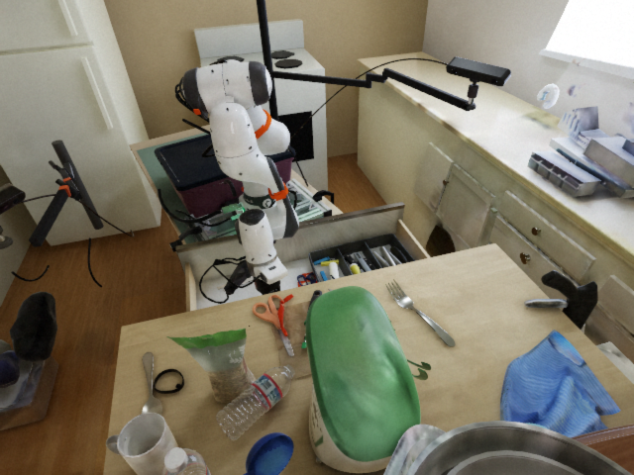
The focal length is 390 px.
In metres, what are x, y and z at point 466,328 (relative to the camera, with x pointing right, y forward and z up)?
(0.356, 0.939, -0.217)

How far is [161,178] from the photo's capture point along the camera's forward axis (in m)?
1.864

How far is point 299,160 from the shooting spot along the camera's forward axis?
9.170 ft

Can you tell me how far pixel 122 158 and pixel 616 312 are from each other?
2.512 m

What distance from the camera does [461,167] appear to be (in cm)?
191.2

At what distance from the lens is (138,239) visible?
272.5 centimetres

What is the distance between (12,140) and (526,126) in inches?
105.48

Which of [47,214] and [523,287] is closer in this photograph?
[47,214]

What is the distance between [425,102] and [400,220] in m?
1.005

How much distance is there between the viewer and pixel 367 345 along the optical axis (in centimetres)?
62.6

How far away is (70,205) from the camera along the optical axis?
2.472 metres

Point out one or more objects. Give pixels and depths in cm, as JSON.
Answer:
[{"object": "grey rack", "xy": [608, 168], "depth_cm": 131.7}, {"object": "clear plastic bottle", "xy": [245, 404], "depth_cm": 74.8}, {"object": "dark cutlery tray", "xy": [367, 252], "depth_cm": 141.4}, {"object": "blue ladle", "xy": [269, 454], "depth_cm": 60.7}, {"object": "white bin", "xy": [344, 367], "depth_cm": 60.7}]

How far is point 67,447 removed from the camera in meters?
1.638

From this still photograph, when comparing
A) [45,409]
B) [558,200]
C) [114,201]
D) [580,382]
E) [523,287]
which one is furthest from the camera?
[114,201]

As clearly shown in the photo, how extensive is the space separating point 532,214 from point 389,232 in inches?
21.36

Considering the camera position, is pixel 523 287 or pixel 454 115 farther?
pixel 454 115

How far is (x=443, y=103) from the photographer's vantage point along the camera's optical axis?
2114 millimetres

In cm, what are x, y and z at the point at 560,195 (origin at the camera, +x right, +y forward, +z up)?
(84.8, 136.9, 14.7)
